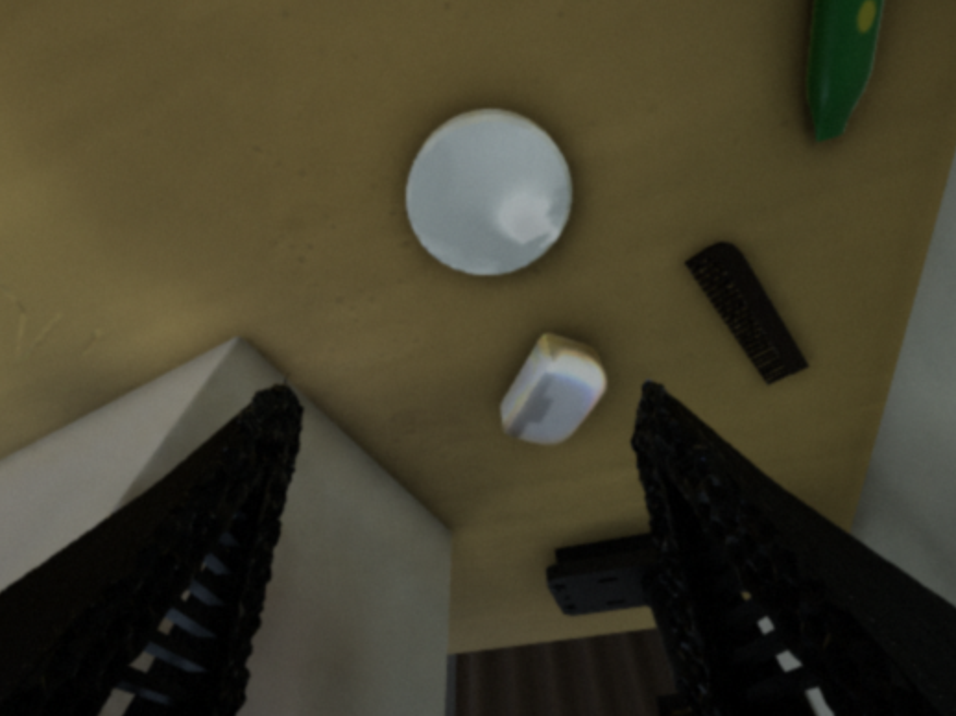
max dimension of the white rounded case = 6.0 cm
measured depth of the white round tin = 16.0 cm
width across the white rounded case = 4.1 cm
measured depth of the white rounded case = 21.2 cm
